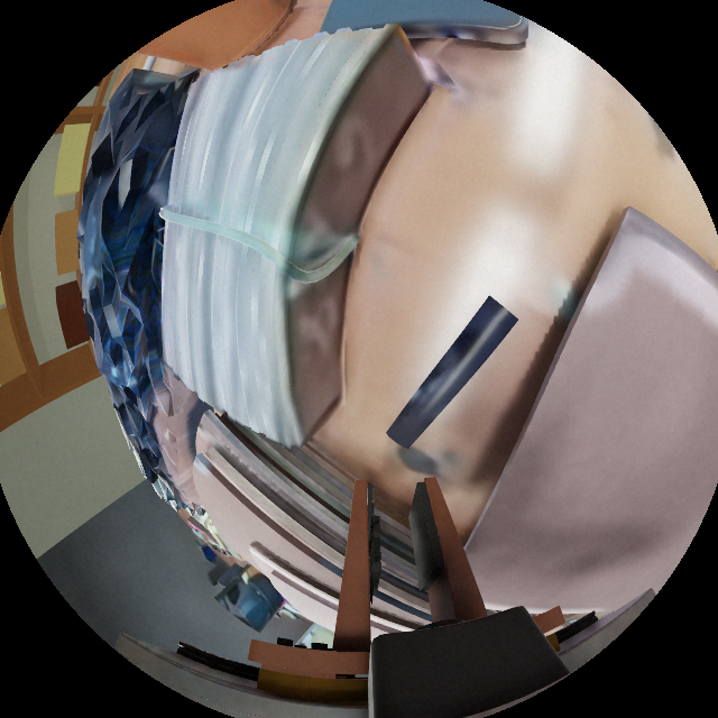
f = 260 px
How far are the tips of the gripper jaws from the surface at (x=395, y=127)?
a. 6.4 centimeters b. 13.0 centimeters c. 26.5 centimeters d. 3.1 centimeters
b
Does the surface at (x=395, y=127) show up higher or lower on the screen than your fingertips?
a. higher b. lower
a
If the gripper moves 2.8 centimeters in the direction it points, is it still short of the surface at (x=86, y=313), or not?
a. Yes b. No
a
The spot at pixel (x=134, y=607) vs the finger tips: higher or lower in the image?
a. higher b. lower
b
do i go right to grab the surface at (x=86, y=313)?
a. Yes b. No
b
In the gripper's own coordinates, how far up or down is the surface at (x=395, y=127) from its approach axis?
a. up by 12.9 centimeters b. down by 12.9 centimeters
a
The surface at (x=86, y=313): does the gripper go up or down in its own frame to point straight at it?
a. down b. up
b
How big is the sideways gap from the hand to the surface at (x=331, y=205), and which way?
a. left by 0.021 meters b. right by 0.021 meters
a
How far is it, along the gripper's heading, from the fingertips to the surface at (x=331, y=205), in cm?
0.8 centimeters
